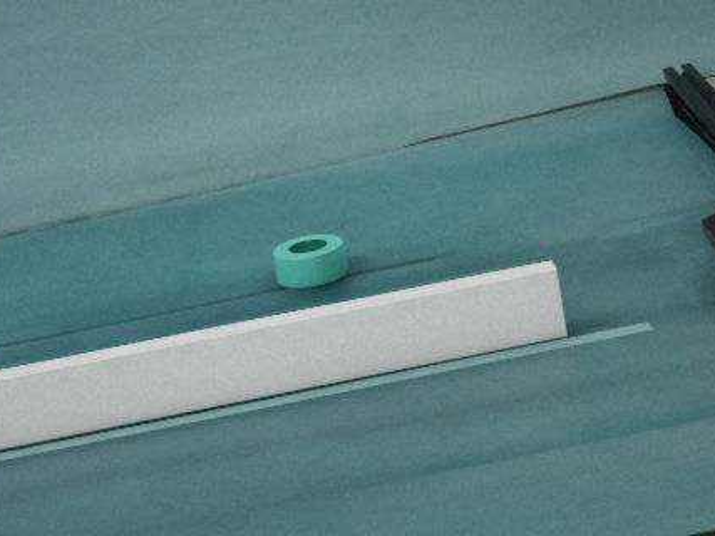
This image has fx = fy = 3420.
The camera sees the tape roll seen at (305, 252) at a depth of 2.09m.
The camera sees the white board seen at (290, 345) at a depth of 1.88m.
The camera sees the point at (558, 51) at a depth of 2.31m.
